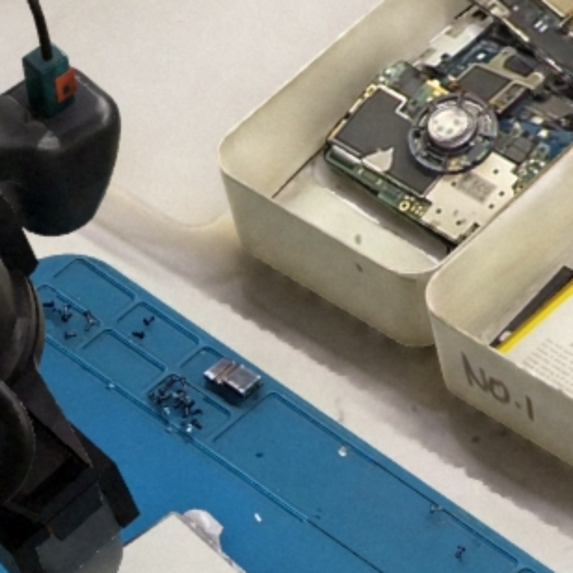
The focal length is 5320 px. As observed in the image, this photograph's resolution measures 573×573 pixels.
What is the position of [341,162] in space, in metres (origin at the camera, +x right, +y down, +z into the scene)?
(0.017, -0.039, 1.657)

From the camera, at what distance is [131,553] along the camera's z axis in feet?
5.139

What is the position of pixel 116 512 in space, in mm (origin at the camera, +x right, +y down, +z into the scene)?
(-47, 62, 1469)

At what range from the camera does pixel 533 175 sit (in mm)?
1637

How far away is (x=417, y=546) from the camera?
5.137 feet

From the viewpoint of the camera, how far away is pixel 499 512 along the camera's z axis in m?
1.574

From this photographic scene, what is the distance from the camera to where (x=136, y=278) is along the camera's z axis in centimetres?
164.9

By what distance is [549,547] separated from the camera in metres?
1.563

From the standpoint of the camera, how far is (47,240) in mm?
1662

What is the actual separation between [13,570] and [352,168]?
0.804 feet

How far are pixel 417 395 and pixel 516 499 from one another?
5.2 centimetres

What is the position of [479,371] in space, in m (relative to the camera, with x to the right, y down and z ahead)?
(0.057, 0.025, 1.579)

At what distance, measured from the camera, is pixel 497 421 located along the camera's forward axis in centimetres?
159.8

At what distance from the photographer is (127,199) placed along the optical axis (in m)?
1.671
